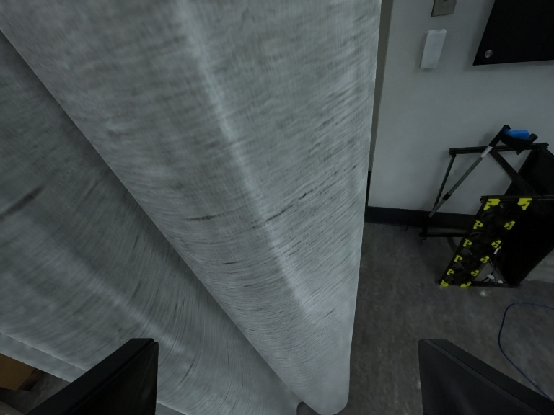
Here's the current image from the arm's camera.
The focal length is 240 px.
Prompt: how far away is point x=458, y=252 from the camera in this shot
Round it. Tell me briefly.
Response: 114 centimetres.

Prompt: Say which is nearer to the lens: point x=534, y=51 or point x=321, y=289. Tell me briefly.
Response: point x=321, y=289

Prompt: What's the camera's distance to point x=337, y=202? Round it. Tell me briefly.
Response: Close to 15 centimetres.

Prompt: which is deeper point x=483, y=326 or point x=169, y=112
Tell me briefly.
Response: I'd go with point x=483, y=326.

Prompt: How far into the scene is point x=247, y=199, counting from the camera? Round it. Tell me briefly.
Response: Approximately 11 centimetres.

